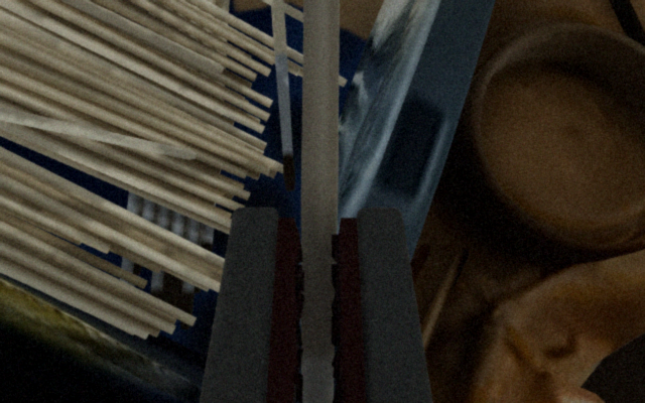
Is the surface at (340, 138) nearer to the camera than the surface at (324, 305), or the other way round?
surface at (324, 305)
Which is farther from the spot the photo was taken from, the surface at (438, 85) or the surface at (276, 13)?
surface at (276, 13)
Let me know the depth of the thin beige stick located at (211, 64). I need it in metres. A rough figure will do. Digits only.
0.26
